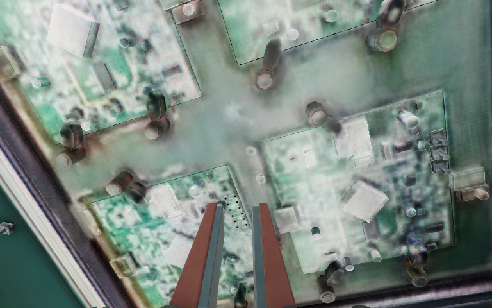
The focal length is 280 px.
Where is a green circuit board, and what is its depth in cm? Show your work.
Pixel: (334, 219)
Opposite edges: (273, 211), (433, 172)
Size in the image = √((433 − 273)² + (211 − 172)²) = 165 px
Physical size ≈ 9.3 cm
Depth = focal length × physical size / size in the image = 280 × 9.3 / 165 = 15.8 cm
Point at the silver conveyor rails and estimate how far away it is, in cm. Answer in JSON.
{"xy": [14, 188], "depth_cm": 17.3}
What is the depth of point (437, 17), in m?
0.13
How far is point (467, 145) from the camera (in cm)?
15.2
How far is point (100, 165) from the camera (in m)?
0.17
